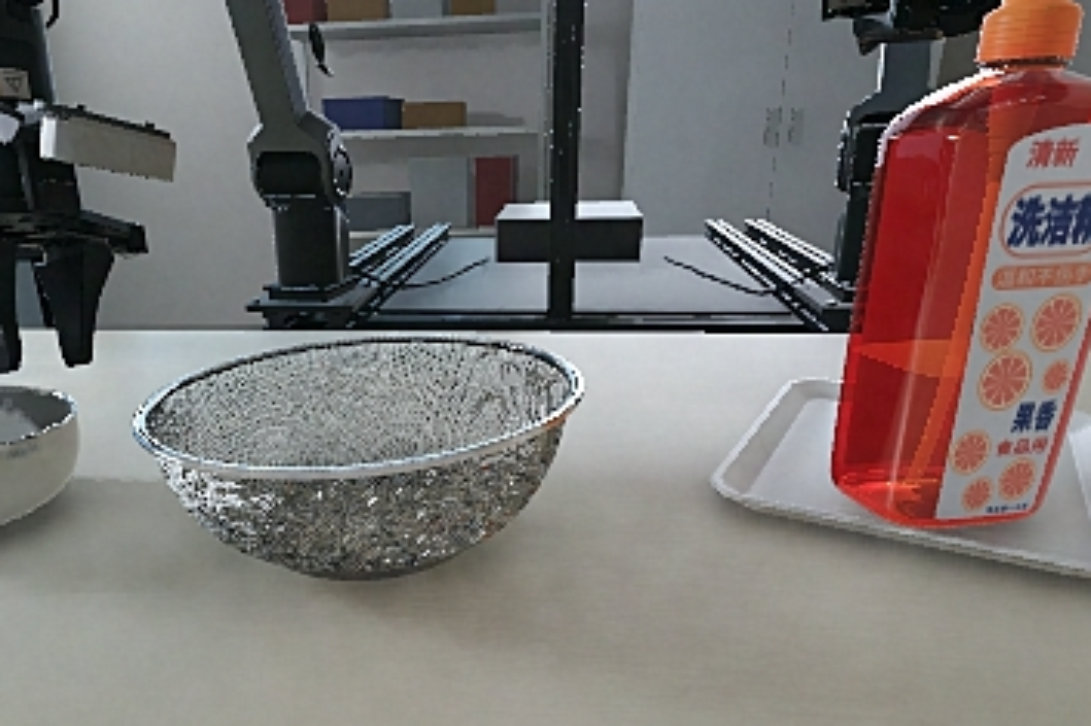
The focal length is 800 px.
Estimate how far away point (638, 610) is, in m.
0.35
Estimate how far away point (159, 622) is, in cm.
35.0
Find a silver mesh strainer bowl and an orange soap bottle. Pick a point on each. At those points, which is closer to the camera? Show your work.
Silver mesh strainer bowl: at (564, 390), depth ≈ 40.7 cm
Orange soap bottle: at (987, 149), depth ≈ 33.5 cm
Depths: 33.5 < 40.7
Closer: orange soap bottle
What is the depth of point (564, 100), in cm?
85.8
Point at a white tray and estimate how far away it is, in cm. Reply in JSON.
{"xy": [1077, 514], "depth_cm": 41.6}
